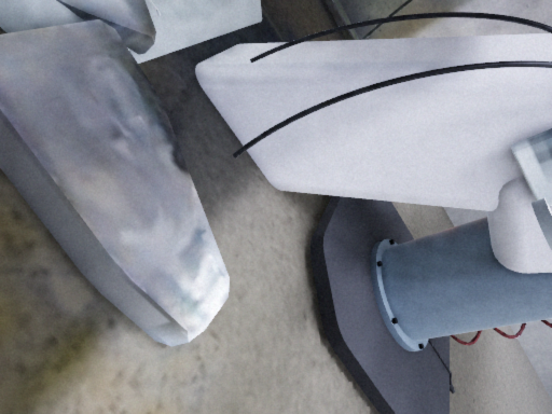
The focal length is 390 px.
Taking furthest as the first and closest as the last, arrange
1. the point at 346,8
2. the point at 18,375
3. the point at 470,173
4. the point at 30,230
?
the point at 346,8, the point at 470,173, the point at 30,230, the point at 18,375

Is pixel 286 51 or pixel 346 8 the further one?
pixel 346 8

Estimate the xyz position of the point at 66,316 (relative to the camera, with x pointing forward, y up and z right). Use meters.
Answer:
(0.321, -0.089, -0.171)

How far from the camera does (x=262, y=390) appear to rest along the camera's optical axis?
45.5 centimetres

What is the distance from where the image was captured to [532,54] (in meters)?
0.453

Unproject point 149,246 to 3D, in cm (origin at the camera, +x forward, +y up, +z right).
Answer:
(34.6, -3.5, -11.1)

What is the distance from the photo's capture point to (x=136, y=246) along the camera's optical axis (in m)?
0.336

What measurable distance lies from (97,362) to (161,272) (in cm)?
8.8

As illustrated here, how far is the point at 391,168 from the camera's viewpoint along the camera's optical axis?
53.5 cm

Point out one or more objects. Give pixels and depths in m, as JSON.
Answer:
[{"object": "tapered slab", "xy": [58, 104], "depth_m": 0.327}]

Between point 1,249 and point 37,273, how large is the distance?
1.22 inches

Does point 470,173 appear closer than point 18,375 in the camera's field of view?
No

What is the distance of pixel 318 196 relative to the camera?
724 millimetres

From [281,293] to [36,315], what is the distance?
12.19 inches

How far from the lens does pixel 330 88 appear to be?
0.506 metres

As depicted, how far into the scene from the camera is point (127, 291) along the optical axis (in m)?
0.334

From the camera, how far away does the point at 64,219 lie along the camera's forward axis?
31.8 cm

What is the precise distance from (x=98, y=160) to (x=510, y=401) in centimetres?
137.8
